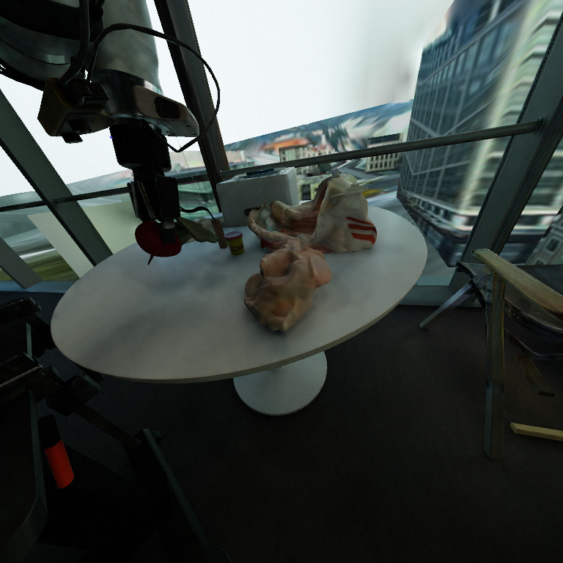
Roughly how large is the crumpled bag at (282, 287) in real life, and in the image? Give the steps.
Actual size ≈ 15.5 cm
Opposite edges: (258, 321), (311, 248)
Apparent size = √((311 − 258)² + (321 − 248)²) = 90 px
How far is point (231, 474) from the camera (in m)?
0.72
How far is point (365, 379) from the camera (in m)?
0.94
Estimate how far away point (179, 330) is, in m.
0.31
